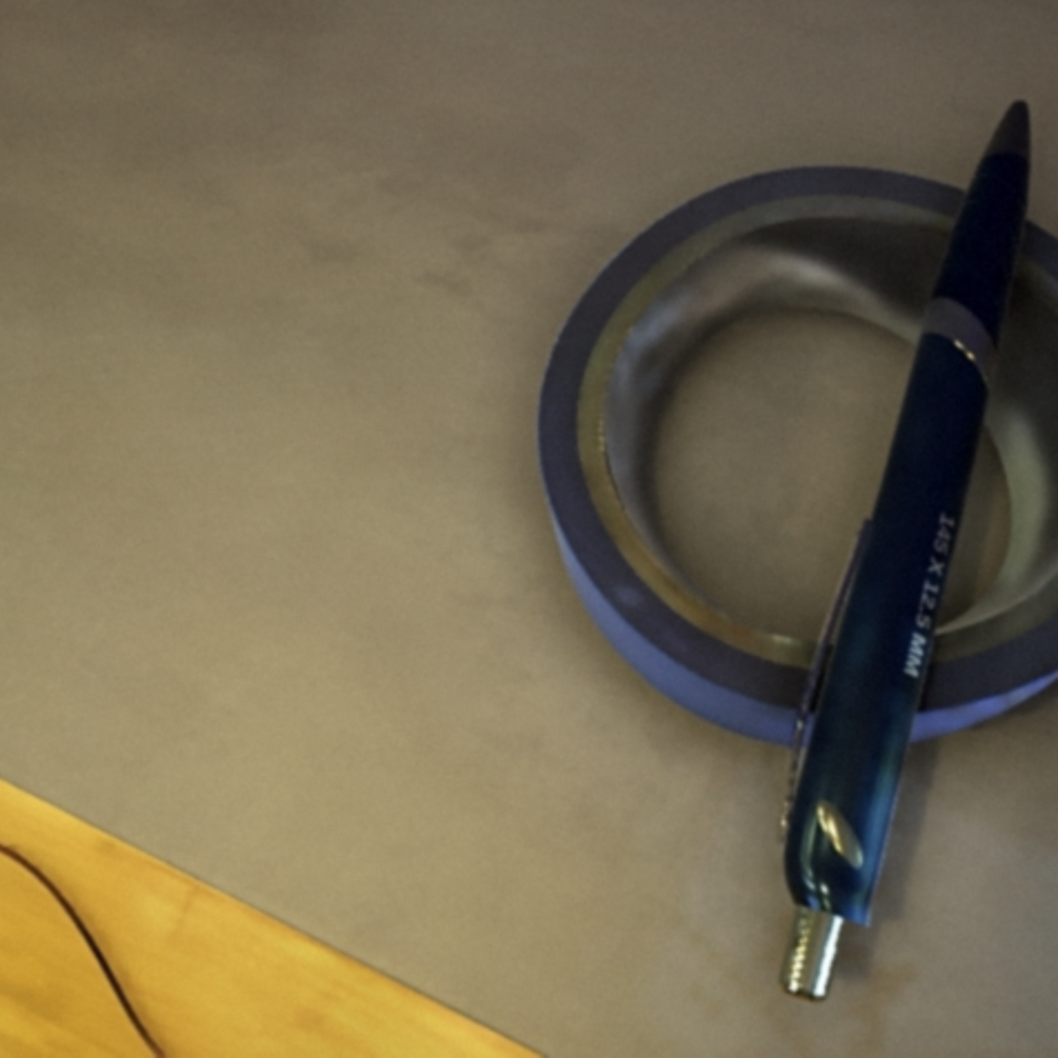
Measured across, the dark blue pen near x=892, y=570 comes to 1.3 cm.
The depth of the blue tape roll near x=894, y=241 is 18.0 cm.
